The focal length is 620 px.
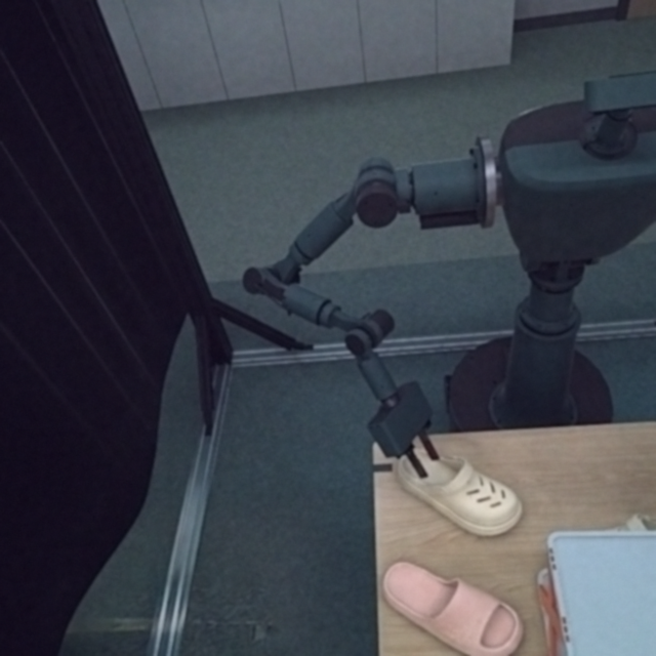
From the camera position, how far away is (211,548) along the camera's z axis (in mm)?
1988

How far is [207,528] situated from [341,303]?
107.5 centimetres

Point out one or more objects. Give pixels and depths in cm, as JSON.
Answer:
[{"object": "pink slide", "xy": [440, 609], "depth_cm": 114.6}]

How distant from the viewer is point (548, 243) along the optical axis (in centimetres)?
119.8

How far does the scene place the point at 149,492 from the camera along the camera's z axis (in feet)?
7.088

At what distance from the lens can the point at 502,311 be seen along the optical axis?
249.4 centimetres

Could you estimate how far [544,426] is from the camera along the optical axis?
175.6cm

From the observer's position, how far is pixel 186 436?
7.545 feet

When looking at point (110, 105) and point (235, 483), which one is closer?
point (110, 105)

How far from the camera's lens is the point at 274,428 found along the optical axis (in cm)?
226.6

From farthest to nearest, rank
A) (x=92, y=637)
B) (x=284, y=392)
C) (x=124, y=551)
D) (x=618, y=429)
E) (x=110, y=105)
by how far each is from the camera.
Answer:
(x=284, y=392), (x=124, y=551), (x=92, y=637), (x=110, y=105), (x=618, y=429)

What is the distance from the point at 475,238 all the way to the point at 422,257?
26.2 centimetres

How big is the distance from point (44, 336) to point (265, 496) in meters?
0.880

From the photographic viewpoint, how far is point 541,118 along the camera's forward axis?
105.4cm

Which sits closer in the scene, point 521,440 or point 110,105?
point 521,440

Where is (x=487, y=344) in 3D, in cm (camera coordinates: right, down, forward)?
(52.4, 5.6, 204.5)

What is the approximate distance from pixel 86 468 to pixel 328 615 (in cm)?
81.9

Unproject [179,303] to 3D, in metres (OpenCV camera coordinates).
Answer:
(-0.623, -0.101, 2.616)
